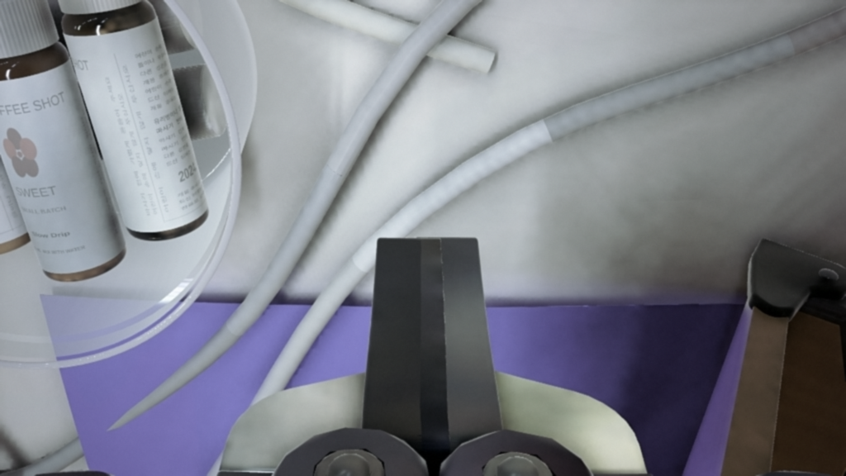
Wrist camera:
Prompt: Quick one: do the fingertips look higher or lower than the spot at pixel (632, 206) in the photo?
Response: lower

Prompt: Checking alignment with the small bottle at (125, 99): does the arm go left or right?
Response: left

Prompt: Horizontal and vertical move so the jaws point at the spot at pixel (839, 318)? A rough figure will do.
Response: 0.12 m right and 0.08 m down

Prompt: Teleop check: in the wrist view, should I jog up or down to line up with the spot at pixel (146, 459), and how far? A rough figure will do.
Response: 0.17 m down

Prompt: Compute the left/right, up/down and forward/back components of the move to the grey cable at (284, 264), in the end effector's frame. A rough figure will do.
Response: 0.04 m left, 0.08 m down and 0.15 m forward

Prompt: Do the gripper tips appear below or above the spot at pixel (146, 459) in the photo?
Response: above

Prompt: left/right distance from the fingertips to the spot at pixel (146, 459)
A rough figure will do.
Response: 0.10 m left

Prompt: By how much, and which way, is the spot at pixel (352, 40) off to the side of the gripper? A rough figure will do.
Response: 0.02 m left

